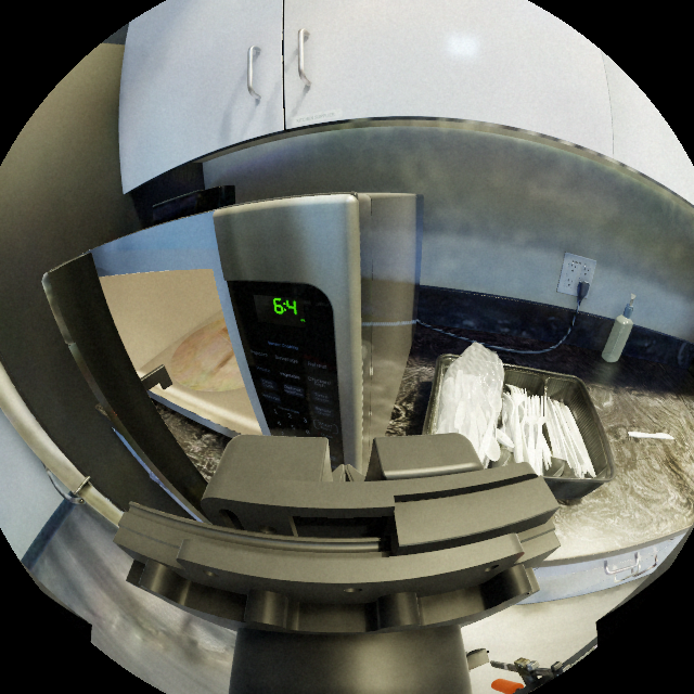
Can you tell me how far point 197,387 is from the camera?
439 mm

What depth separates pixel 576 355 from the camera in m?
0.560

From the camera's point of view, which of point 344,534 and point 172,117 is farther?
point 172,117

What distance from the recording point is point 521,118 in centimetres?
20.1

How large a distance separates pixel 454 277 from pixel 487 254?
10.7 centimetres

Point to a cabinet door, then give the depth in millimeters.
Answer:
[211, 75], 253 millimeters

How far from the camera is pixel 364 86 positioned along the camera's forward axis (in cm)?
23.8

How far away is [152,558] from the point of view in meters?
0.026

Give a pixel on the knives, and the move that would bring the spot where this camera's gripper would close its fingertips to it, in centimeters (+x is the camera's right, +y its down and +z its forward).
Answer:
[560, 425], offset (36.7, 6.1, 19.7)

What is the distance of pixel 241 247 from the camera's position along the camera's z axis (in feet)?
0.513

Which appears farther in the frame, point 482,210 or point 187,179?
point 187,179

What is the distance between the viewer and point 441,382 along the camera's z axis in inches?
17.15

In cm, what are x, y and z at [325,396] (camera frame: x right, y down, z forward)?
(-1.6, 3.8, 20.5)

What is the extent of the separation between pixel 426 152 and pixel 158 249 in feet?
1.953

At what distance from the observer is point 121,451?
20.78 inches

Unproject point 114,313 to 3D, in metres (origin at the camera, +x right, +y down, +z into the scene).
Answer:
(-0.497, -0.071, 0.422)

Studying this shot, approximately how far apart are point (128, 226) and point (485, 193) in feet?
2.923

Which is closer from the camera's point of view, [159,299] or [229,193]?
[229,193]

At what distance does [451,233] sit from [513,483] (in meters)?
0.674
